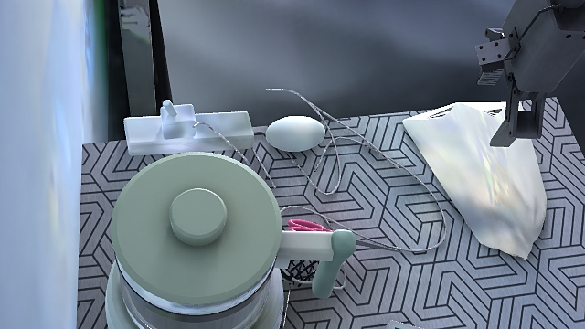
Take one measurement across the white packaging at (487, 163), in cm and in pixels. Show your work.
Physical size ≈ 22.1 cm
Opposite edges: (449, 105), (536, 239)
Size in the image = √((536 − 449)² + (239 − 105)²) = 160 px
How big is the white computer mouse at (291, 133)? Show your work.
Physical size ≈ 7.7 cm
Opposite edges: (266, 133), (325, 133)
Size in the image = 325 − 266 = 59 px
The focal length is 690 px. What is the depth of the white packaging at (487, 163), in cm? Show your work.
Depth = focal length × physical size ÷ size in the image = 690 × 22.1 ÷ 160 = 95.3 cm
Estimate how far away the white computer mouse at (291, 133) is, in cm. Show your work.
Depth = focal length × physical size ÷ size in the image = 690 × 7.7 ÷ 59 = 90.1 cm
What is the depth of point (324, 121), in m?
0.911
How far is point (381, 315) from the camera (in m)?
0.789
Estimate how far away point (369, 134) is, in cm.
92.2
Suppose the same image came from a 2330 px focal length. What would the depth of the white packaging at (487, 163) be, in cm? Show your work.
Depth = focal length × physical size ÷ size in the image = 2330 × 22.1 ÷ 160 = 321.8 cm
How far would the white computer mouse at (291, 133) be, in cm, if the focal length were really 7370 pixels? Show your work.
Depth = focal length × physical size ÷ size in the image = 7370 × 7.7 ÷ 59 = 961.8 cm
